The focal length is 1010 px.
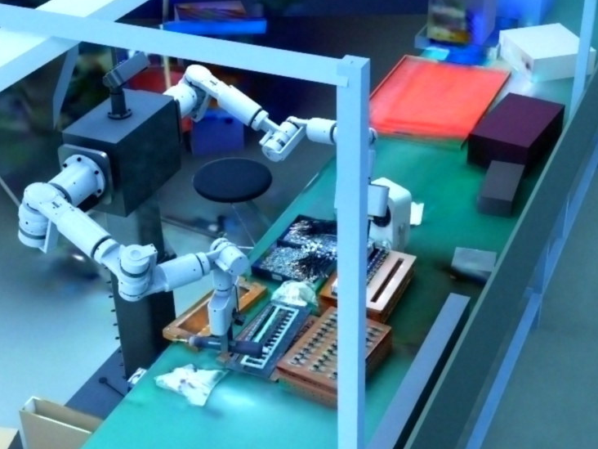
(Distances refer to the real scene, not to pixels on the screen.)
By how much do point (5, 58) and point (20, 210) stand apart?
1.070m

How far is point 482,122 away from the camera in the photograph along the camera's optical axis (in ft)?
12.382

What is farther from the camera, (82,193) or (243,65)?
(82,193)

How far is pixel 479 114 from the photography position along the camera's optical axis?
410.3 centimetres

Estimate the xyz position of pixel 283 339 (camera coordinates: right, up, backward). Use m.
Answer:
(-0.043, -0.331, -2.902)

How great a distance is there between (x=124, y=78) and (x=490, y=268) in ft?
4.126

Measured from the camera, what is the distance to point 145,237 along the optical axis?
297.3 cm

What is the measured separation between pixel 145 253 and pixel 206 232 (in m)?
2.343

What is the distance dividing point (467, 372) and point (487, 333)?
184 millimetres

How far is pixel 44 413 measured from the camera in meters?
2.836

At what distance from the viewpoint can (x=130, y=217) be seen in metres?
2.922

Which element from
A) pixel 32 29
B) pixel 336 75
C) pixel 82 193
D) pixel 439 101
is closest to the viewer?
pixel 336 75

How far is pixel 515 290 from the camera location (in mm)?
2978

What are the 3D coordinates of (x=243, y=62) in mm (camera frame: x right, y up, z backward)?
(-80, 232, -1455)

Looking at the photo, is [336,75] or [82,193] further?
[82,193]

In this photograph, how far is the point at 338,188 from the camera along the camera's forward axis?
149.9cm

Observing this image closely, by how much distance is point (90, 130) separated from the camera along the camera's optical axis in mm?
2746
